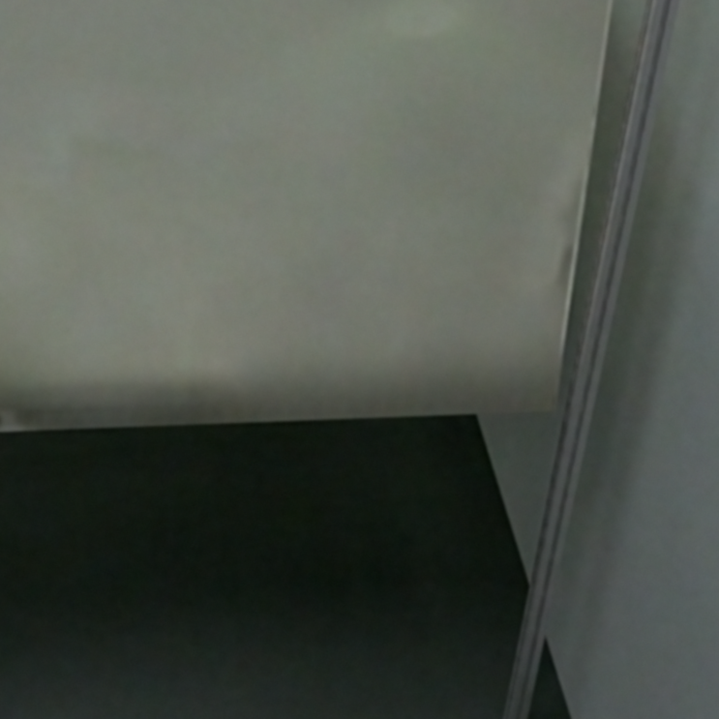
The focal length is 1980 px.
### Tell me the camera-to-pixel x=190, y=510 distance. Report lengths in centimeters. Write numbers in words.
Three hundred fifty-three centimetres.

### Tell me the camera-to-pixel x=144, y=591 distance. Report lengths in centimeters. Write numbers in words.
Three hundred thirty-seven centimetres.

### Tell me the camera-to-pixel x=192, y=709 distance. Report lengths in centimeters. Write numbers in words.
Three hundred eighteen centimetres.

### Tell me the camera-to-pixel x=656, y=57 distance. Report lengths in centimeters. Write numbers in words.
Two hundred thirty-eight centimetres.

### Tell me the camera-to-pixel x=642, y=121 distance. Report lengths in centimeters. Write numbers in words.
Two hundred forty-four centimetres.

